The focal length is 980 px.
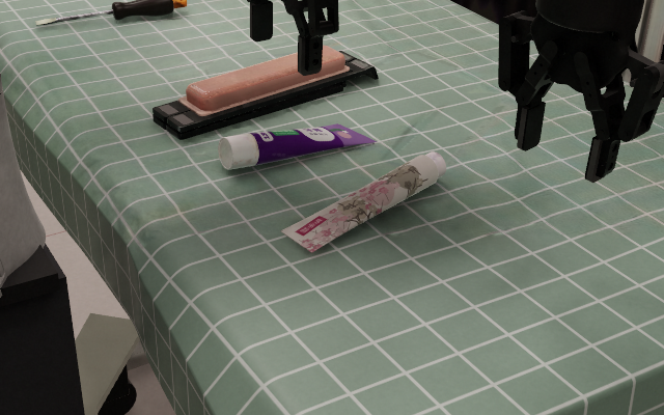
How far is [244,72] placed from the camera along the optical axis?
1.082m

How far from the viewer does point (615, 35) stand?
2.270 feet

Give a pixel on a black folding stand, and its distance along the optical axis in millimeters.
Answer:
(174,113), 1037 millimeters

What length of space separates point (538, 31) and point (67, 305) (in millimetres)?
441

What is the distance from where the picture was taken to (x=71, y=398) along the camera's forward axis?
872mm

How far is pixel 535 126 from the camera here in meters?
0.787

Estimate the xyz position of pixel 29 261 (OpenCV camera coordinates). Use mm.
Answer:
(-245, 44, 799)

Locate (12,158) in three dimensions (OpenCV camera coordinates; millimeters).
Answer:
(-254, -39, 785)

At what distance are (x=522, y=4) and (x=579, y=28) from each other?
999 millimetres

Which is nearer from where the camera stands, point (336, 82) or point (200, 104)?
point (200, 104)

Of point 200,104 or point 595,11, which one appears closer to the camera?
point 595,11

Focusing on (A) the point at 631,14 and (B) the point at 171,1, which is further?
(B) the point at 171,1

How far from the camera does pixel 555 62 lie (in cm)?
73.6

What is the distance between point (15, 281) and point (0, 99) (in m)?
0.143

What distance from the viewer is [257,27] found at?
0.961 metres

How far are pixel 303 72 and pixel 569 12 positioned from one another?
290 millimetres

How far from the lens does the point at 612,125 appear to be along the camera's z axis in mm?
722

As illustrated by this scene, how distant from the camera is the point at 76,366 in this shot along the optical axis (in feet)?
2.817

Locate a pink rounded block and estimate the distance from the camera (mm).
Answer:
(279, 67), 1093 mm
